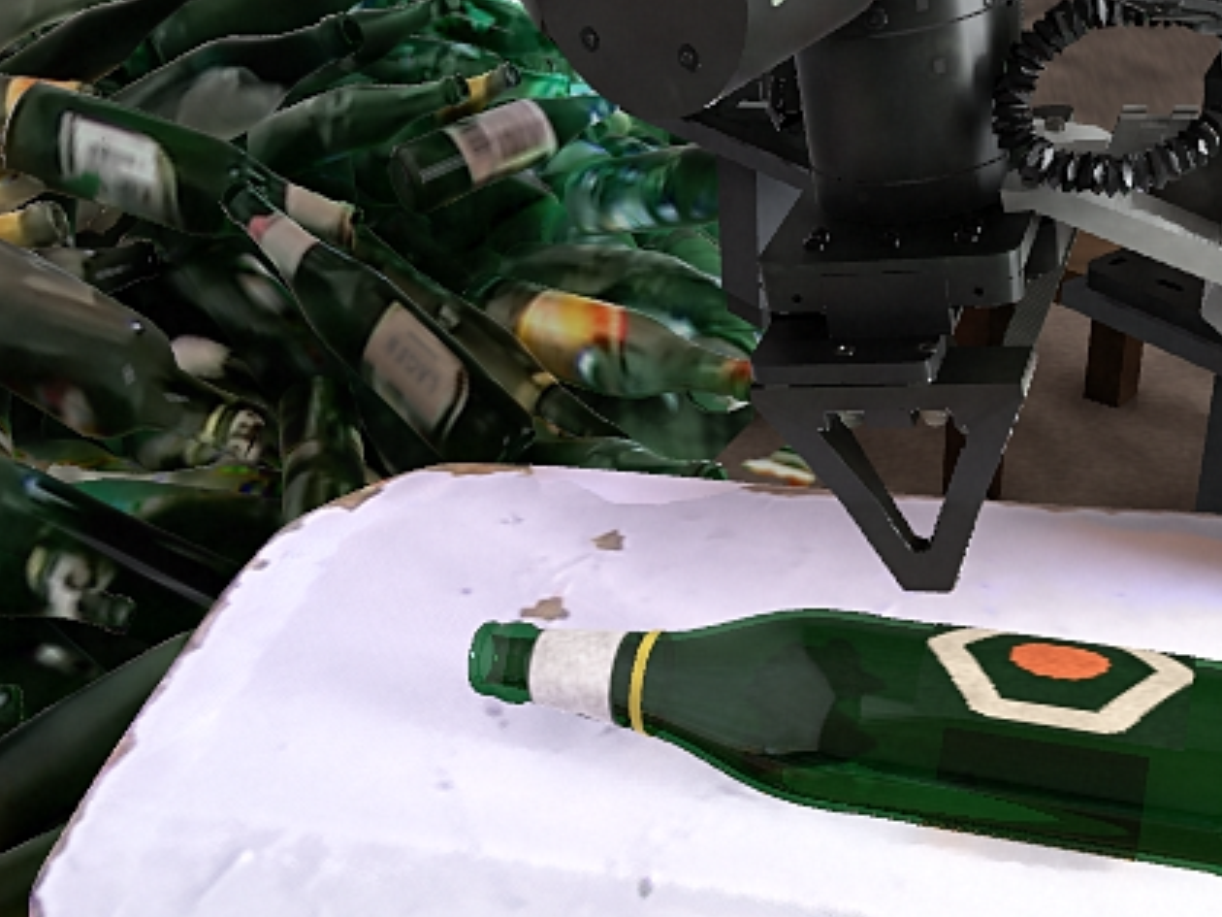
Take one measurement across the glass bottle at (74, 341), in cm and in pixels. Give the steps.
Real span ≈ 8.7 cm
Edges: (40, 410), (100, 291)
Span in pixels = √((100 - 40)² + (410 - 291)²) = 133 px
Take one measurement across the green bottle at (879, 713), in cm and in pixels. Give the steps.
Real span ≈ 6.3 cm
Edges: (866, 814), (892, 617)
Span in pixels = √((892 - 866)² + (814 - 617)²) = 199 px
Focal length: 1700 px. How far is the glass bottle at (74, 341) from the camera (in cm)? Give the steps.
Depth = focal length × real span / span in pixels = 1700 × 8.7 / 133 = 111.2 cm
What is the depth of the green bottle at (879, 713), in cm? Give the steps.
Depth = focal length × real span / span in pixels = 1700 × 6.3 / 199 = 53.8 cm
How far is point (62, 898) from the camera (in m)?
0.557
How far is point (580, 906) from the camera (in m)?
0.539
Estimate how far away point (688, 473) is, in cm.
97.0
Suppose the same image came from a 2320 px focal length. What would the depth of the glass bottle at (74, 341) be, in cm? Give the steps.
Depth = focal length × real span / span in pixels = 2320 × 8.7 / 133 = 151.8 cm
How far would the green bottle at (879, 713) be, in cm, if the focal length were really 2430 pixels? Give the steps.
Depth = focal length × real span / span in pixels = 2430 × 6.3 / 199 = 76.9 cm
